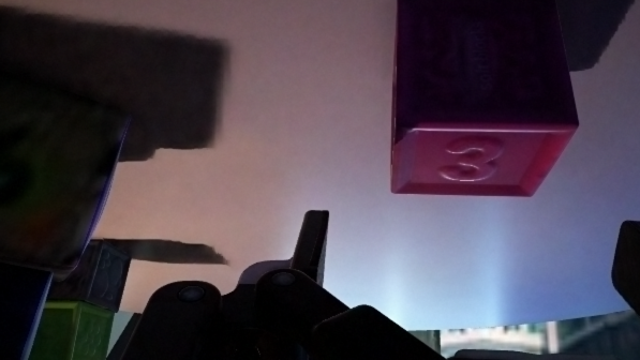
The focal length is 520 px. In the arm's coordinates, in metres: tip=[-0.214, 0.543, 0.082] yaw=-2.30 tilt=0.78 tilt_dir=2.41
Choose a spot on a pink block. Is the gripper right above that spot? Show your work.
Pink block: at (456, 48)
Where the gripper would land: (458, 162)
Gap right in the picture ≈ -0.003 m
Gap up in the picture ≈ 0.026 m
Picture right, in the arm's axes = (cos(yaw), sin(yaw)) = (cos(-2.30), sin(-2.30)) = (-0.666, -0.746)
Picture up, in the arm's axes = (-sin(yaw), cos(yaw)) = (0.746, -0.666)
Move = gap right × picture right + gap up × picture up = -0.003 × (-0.666, -0.746) + 0.026 × (0.746, -0.666) = (0.021, -0.015) m
New position = tip + move = (-0.214, 0.543) + (0.021, -0.015) = (-0.193, 0.528) m
Distance to move = √(0.021² + (-0.015)²) = 0.026 m
Lined up (within 0.02 m)? 0.026 ≥ 0.02, so no
